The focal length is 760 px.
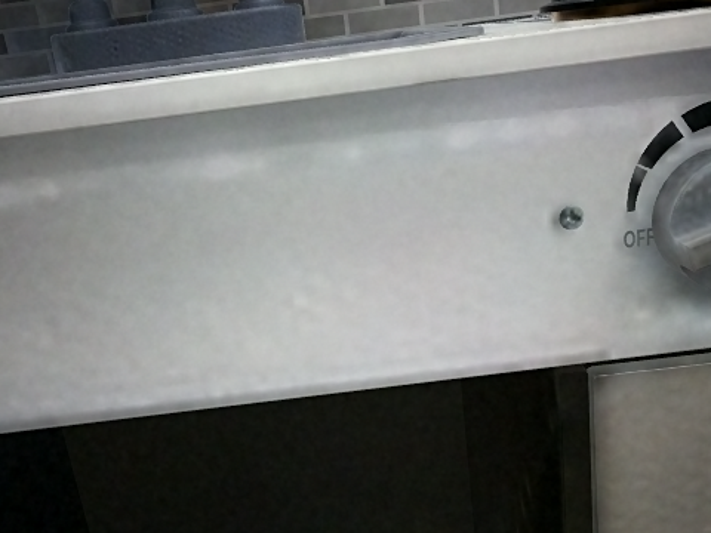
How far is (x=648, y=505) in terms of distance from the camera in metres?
0.258

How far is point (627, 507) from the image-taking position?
0.259 meters

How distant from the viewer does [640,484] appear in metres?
0.256

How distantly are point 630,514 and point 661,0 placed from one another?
16.5cm

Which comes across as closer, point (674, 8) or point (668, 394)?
point (674, 8)

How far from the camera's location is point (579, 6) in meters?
0.221

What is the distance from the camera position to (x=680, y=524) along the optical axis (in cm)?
26.1

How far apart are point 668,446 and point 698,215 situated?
0.084m

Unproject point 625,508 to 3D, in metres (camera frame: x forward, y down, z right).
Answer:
(0.259, 0.082, 0.092)

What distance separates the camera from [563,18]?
0.238 m

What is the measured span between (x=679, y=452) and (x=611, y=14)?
0.466ft

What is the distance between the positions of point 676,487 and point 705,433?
22mm

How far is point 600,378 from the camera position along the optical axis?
0.802 feet

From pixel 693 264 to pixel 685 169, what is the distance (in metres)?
0.029

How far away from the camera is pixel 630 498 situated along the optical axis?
0.258 meters

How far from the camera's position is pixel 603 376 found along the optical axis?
0.244 meters

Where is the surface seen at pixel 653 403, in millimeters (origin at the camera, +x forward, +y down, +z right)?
(247, 44, 97)

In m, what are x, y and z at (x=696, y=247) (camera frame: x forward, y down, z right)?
(0.202, -0.005, 0.091)

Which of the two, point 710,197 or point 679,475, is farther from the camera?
point 679,475
